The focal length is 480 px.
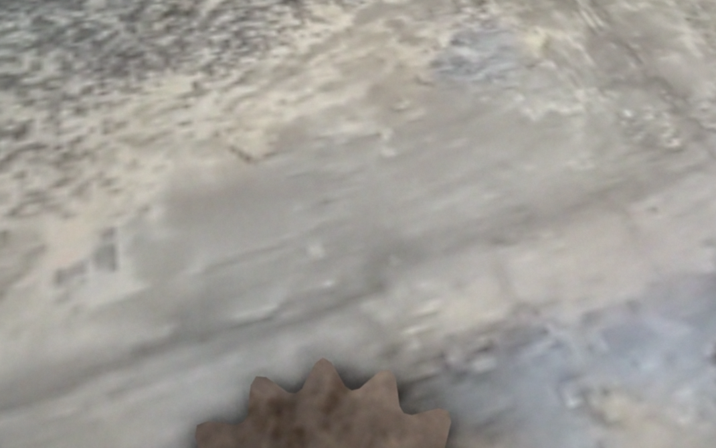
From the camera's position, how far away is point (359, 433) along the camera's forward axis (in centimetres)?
8.8

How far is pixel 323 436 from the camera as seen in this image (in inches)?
3.47

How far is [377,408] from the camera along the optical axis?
0.09 m

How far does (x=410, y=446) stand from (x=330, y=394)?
0.057 feet

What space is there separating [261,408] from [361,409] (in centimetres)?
1.9

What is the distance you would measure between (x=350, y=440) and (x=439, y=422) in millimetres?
17

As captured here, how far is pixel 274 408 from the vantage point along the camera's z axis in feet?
0.30

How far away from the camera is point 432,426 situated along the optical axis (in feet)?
0.29

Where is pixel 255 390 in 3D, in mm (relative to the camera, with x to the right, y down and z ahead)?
(-20, 32, 92)

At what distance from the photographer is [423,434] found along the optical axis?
8.9cm

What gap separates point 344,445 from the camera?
0.09 m

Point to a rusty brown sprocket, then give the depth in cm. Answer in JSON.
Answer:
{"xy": [361, 418], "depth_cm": 9.0}

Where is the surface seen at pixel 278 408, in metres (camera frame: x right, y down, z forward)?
(-0.015, 0.035, 0.090)

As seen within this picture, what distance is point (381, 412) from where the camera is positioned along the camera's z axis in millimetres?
90
